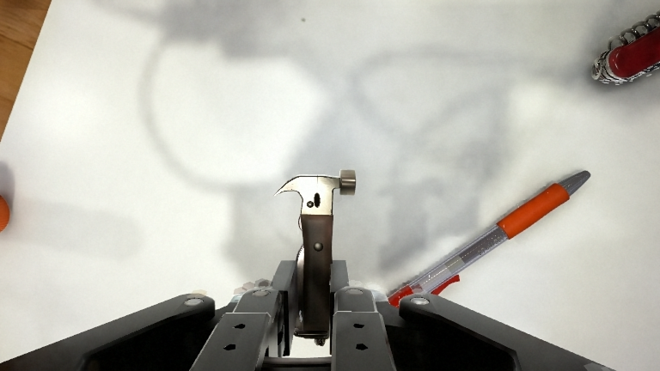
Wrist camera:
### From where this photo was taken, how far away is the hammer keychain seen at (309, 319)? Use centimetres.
about 15.5 cm

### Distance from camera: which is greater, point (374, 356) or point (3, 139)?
point (3, 139)

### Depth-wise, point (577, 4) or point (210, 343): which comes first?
point (210, 343)

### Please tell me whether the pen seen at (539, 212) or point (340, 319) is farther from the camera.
the pen seen at (539, 212)

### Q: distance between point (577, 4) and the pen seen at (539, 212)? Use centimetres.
about 11.4 cm

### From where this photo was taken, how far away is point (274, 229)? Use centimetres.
about 22.0 cm

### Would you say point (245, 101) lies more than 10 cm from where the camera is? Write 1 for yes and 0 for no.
1

